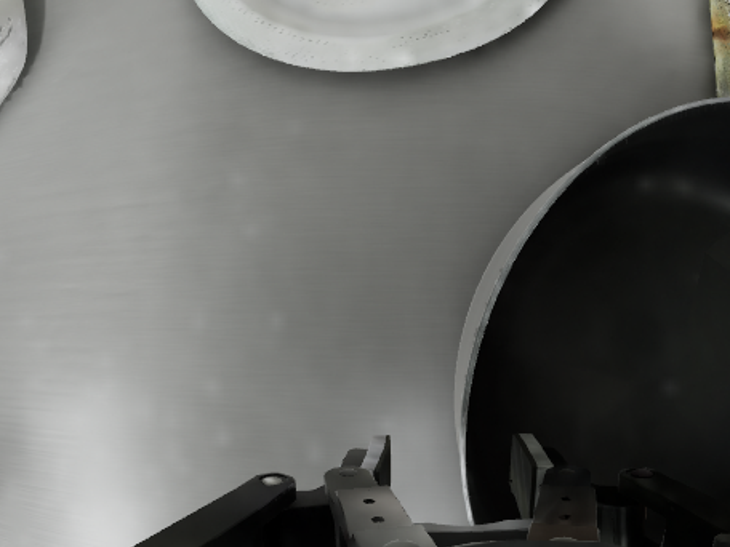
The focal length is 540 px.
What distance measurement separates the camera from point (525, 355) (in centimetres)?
25.7

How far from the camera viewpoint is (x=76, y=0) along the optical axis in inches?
11.51

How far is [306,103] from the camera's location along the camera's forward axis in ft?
0.895

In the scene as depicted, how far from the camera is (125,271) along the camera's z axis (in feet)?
0.939

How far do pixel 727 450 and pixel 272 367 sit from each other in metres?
0.260

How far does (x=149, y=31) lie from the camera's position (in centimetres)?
28.5

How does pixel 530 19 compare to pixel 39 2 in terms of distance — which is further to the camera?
pixel 39 2

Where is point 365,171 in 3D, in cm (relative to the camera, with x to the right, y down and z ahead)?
(0.0, -5.2, 26.9)

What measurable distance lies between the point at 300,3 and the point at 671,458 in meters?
0.322

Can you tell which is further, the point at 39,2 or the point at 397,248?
the point at 39,2

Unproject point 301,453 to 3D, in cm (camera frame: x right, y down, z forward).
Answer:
(-3.5, 9.5, 27.4)

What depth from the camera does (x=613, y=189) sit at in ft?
0.808

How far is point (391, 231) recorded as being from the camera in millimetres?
267

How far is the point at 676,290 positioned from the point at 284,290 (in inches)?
8.07

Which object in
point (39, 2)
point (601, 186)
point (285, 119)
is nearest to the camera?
point (601, 186)

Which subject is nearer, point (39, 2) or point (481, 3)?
point (481, 3)

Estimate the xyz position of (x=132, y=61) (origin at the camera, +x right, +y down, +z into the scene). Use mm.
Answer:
(-140, -129, 286)

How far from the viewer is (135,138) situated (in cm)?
28.5

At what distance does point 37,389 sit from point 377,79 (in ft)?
0.906

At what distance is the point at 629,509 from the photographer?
10.9 centimetres

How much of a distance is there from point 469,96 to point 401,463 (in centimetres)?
19.4

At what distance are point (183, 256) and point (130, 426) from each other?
0.344ft

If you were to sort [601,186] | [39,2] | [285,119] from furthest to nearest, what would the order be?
[39,2], [285,119], [601,186]
